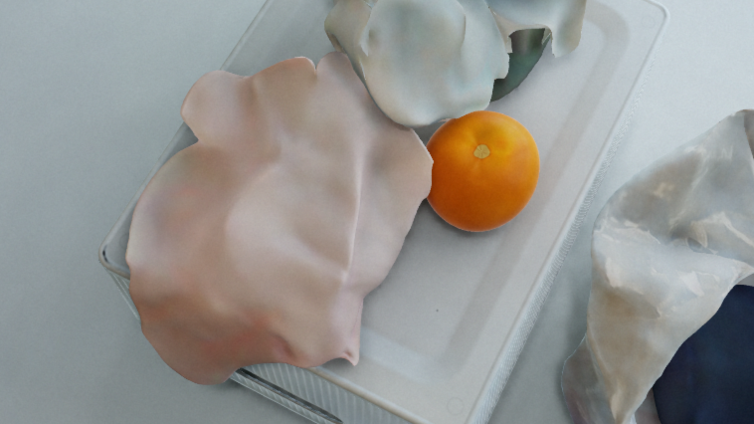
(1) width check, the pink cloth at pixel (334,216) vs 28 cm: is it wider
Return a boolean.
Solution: false
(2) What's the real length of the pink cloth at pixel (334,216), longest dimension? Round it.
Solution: 24 cm
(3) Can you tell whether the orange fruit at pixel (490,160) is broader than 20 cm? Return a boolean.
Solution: false
